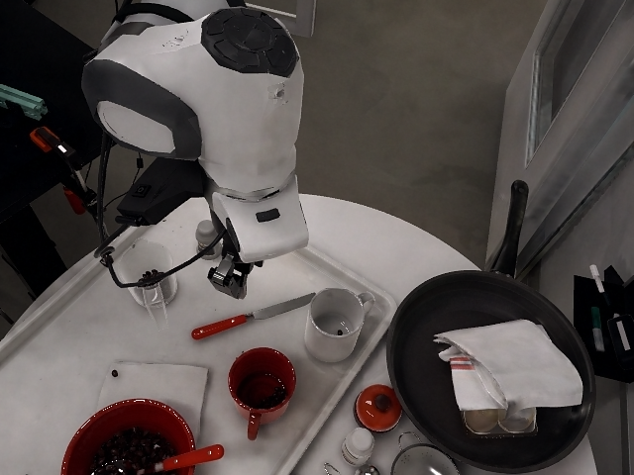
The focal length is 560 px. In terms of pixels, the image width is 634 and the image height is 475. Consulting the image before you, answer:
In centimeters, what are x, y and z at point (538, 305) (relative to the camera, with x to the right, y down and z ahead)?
(35.9, 11.0, 90.4)

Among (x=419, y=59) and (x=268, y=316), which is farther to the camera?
(x=419, y=59)

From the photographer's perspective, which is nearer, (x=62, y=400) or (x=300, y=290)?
(x=62, y=400)

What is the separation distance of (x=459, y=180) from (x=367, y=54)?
29.52 inches

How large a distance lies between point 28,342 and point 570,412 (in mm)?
817

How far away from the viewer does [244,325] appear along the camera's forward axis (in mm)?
882

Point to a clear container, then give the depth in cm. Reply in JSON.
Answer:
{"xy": [143, 252], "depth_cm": 86.7}

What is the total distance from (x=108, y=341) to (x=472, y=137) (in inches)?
67.92

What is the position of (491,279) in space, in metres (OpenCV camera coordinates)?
(0.287, 0.069, 0.915)

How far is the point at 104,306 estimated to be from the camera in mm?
880

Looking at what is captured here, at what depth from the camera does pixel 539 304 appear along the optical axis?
2.957 feet

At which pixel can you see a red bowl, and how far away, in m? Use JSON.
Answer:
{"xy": [151, 411], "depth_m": 0.755}

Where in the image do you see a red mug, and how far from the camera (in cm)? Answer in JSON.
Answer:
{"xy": [252, 378], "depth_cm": 83.4}

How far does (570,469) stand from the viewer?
2.645 feet

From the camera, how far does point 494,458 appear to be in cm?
79.6

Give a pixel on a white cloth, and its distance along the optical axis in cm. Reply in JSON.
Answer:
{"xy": [482, 372], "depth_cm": 77.8}

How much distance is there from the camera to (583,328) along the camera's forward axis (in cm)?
109.9

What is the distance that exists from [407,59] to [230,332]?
1.879 m

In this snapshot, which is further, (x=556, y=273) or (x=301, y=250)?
(x=556, y=273)

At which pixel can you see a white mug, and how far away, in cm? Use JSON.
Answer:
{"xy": [325, 305], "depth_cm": 86.2}

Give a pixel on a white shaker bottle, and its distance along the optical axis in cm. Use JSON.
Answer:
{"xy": [363, 443], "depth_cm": 73.3}

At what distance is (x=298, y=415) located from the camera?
811 millimetres

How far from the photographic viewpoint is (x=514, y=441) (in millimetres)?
816
